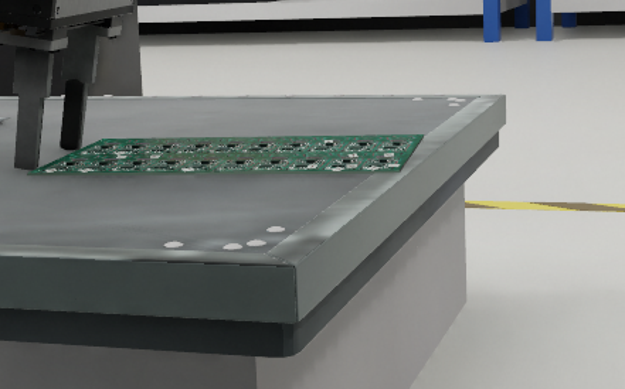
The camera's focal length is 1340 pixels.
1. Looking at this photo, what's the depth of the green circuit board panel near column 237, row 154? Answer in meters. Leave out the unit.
0.820
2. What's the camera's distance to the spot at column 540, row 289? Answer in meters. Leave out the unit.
1.121
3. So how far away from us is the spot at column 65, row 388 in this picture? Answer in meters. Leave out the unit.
0.621
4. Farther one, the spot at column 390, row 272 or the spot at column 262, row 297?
spot at column 390, row 272
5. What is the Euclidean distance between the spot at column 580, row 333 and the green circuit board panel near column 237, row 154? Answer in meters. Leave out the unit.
0.326
